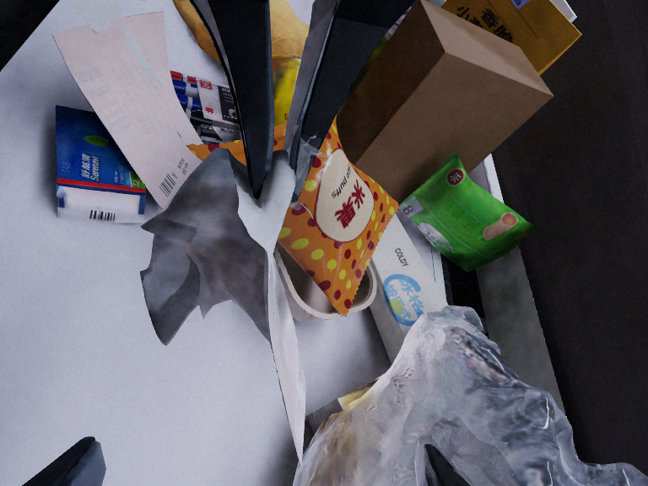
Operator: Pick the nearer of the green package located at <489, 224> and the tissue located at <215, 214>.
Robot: It's the tissue.
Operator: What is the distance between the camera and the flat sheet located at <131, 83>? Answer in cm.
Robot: The depth is 46.2 cm.
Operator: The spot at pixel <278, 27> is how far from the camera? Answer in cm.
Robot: Its depth is about 68.0 cm.
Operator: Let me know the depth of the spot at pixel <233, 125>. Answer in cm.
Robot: The depth is 57.3 cm.
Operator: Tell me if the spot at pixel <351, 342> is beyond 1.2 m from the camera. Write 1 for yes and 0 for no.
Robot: 0
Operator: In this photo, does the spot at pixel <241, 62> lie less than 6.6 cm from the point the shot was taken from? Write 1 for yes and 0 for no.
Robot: 0
